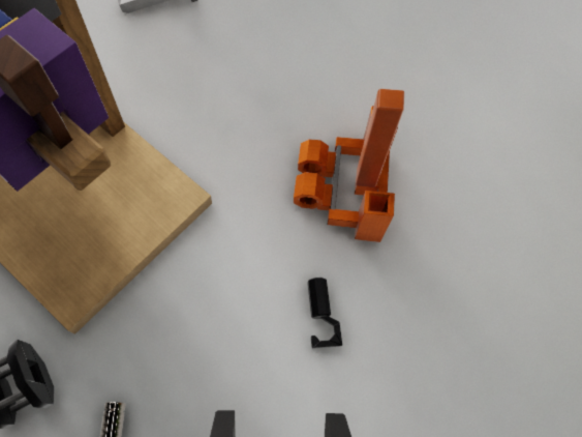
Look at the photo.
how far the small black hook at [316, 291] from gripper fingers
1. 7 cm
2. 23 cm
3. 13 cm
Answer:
3
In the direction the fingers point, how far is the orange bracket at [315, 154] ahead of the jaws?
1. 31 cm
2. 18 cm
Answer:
2
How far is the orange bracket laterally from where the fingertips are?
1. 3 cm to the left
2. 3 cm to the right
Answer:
2
